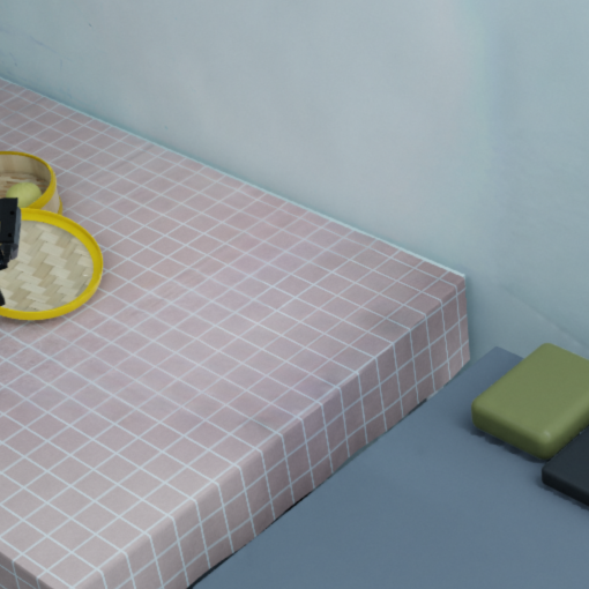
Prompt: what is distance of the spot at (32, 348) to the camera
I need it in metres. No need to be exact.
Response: 2.4

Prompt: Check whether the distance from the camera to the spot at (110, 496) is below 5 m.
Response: Yes

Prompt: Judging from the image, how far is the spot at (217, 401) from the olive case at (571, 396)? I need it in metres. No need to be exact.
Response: 0.5

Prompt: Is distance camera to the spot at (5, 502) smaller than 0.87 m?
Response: No

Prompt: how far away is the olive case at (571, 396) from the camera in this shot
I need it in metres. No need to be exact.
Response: 2.1

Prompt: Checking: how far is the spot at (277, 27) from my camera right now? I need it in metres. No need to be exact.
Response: 2.5

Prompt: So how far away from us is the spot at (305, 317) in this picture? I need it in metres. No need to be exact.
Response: 2.4

